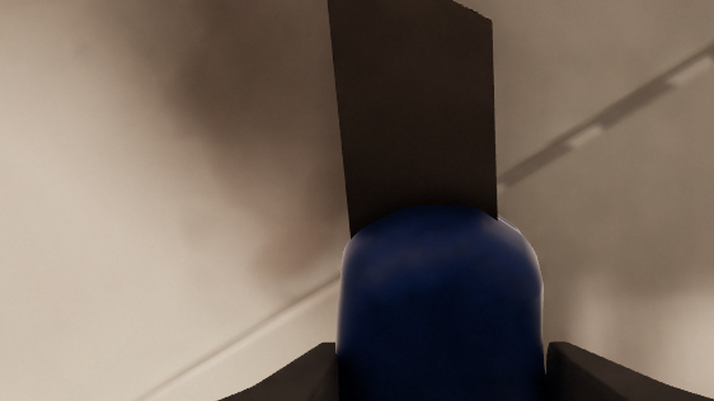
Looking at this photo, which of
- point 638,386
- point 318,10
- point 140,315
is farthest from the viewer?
point 140,315

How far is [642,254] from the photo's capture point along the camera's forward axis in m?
0.199

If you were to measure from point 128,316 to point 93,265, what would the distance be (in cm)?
1.3

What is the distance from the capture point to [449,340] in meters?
0.123

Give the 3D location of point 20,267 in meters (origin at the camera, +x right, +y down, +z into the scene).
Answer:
(-0.065, 0.013, 0.203)

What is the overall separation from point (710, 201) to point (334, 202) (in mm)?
71

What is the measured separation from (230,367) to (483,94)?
0.372 feet

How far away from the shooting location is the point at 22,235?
20.0 cm

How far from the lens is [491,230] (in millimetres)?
121

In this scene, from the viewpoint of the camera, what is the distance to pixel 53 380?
0.708 feet

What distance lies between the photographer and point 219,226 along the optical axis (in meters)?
0.198

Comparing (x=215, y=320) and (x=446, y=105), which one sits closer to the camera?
(x=446, y=105)

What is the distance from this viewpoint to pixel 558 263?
0.656 ft

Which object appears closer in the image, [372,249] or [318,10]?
[372,249]

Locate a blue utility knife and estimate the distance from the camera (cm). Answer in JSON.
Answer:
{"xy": [421, 55], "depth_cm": 11.6}

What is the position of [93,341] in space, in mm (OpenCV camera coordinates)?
(-53, 29, 211)

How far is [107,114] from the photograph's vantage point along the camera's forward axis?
187 millimetres

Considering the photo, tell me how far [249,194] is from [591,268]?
0.067 m
